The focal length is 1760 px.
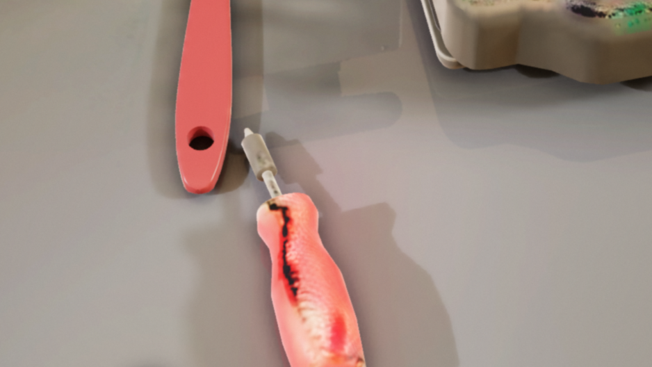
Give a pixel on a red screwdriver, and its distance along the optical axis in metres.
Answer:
(305,304), 0.529 metres

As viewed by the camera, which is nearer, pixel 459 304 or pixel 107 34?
pixel 459 304

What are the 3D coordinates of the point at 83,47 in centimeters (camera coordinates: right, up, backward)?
(-8.3, 4.7, -60.4)

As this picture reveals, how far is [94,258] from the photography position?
0.563m

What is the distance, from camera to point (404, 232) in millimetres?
566

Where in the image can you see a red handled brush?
(199, 99)

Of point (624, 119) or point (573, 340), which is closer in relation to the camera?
point (573, 340)

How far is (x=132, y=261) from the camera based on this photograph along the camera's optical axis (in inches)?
22.15

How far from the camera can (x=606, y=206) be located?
1.869 feet

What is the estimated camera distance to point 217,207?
572mm

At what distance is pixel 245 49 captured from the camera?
60.3cm

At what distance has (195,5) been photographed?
60.3cm

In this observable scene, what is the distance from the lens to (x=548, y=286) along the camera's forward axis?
55.5 cm

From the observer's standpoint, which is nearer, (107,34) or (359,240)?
(359,240)

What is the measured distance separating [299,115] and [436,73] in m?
0.049

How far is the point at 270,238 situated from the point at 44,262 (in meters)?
0.075

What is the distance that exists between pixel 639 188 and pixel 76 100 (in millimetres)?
190

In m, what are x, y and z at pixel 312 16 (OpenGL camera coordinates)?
(-0.005, 0.058, -0.609)

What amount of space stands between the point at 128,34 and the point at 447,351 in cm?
16.0
